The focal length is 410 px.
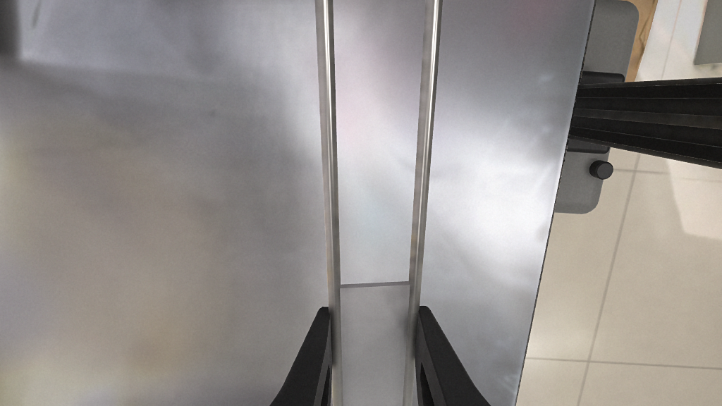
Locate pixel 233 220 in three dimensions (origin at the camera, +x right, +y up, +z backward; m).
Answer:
(-0.094, -0.013, -0.304)

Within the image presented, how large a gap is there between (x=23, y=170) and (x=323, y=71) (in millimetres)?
310

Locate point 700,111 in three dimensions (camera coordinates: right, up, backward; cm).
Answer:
(40.7, 10.9, -49.5)

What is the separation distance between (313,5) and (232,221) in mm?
160

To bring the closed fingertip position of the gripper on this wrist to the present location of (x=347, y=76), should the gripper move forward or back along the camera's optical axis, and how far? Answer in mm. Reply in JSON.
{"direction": "forward", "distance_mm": 156}

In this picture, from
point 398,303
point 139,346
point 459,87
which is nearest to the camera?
point 398,303

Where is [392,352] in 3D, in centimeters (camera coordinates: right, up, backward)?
(0.9, -4.5, -12.3)

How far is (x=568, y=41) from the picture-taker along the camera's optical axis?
0.907 ft

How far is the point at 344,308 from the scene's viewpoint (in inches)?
4.50

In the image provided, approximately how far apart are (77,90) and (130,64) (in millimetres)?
41

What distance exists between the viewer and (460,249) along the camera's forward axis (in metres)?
0.312

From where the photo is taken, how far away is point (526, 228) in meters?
0.309

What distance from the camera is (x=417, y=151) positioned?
96 mm

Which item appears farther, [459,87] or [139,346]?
[139,346]

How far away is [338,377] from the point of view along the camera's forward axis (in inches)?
4.90

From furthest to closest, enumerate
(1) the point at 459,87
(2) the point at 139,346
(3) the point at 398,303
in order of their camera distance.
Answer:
(2) the point at 139,346 → (1) the point at 459,87 → (3) the point at 398,303

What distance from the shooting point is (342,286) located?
0.367 feet

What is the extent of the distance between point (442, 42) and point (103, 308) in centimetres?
31.9

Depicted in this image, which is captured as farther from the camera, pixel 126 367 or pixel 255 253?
pixel 126 367

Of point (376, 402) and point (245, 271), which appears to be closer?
point (376, 402)

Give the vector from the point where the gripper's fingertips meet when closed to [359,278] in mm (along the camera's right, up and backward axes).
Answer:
(-5, -24, -193)

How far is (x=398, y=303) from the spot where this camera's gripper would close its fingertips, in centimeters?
1.3

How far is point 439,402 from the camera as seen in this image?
9.0cm

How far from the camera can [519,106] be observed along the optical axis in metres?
0.287

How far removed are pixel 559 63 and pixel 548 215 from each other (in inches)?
4.24

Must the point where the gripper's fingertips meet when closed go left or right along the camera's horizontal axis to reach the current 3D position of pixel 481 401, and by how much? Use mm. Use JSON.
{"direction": "right", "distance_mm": 21}

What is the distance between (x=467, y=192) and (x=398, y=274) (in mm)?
81
